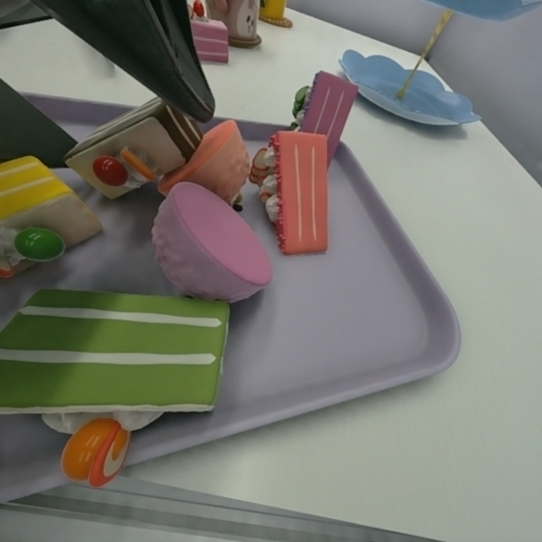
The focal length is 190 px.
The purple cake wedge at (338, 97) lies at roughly 145 mm from the camera.
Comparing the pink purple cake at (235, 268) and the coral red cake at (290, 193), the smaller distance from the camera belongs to the pink purple cake.
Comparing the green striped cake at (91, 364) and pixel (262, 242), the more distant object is pixel (262, 242).
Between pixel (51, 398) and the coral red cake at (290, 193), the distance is 126 mm.
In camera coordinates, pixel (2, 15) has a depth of 200 mm.
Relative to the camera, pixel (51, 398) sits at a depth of 48 mm.
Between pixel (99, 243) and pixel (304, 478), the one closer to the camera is pixel (304, 478).
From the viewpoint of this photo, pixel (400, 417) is 93 mm away.
